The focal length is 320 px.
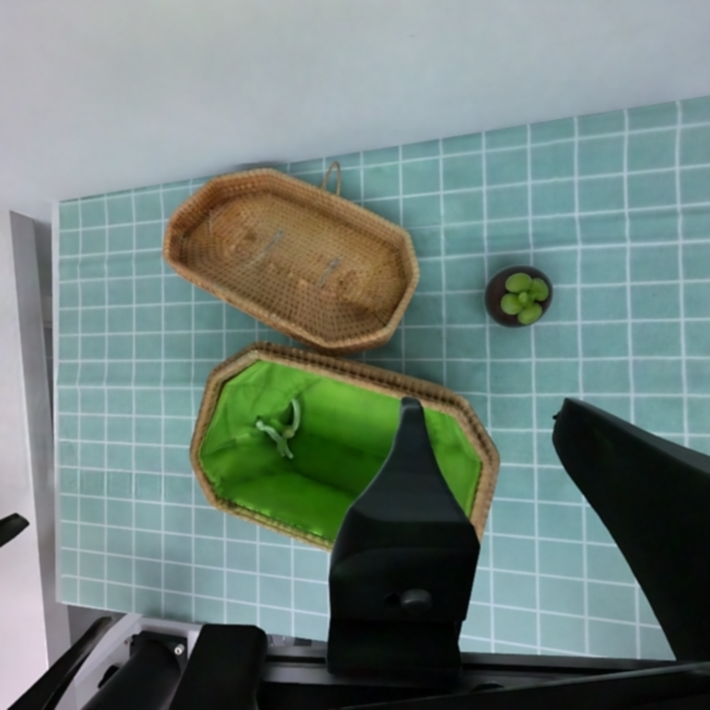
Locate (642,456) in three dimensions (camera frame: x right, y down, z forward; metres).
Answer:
(0.076, 0.027, 0.084)

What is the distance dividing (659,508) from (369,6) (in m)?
0.33

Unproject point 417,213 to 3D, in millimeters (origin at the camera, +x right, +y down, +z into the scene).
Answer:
(74, -167, 374)

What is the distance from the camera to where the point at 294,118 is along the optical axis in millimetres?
331

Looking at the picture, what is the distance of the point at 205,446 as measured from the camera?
295 mm

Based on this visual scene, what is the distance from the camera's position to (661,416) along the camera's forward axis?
1.060 ft

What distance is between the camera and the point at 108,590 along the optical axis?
447 mm

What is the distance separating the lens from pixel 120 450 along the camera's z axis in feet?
1.46

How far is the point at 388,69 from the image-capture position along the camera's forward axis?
0.915 feet

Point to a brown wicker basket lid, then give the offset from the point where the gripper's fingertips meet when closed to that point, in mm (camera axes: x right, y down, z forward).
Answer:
(265, 233), offset (-153, -165, 246)

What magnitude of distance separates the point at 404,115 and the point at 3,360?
2.192 feet

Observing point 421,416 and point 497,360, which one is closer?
point 421,416

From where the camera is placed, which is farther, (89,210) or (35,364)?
(35,364)

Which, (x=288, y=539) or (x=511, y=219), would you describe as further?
(x=288, y=539)

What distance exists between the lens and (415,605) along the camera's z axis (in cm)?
5.0

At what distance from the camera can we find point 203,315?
425 mm

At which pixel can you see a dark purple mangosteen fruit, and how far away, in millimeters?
[532,299], 291 millimeters

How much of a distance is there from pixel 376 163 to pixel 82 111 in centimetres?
30.2

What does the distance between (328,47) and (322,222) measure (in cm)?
15.1
